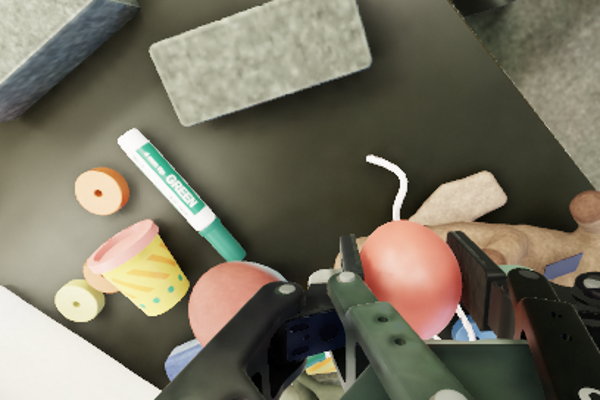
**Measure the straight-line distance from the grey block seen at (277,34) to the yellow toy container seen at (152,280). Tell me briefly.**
~19 centimetres

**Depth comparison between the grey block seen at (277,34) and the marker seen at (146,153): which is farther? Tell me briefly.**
The marker, by depth.

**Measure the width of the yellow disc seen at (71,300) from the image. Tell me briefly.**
Probably around 3 centimetres.

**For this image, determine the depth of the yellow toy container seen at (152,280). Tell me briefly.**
Maybe 28 centimetres.

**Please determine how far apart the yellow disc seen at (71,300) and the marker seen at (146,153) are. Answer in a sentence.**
The distance is about 15 centimetres.

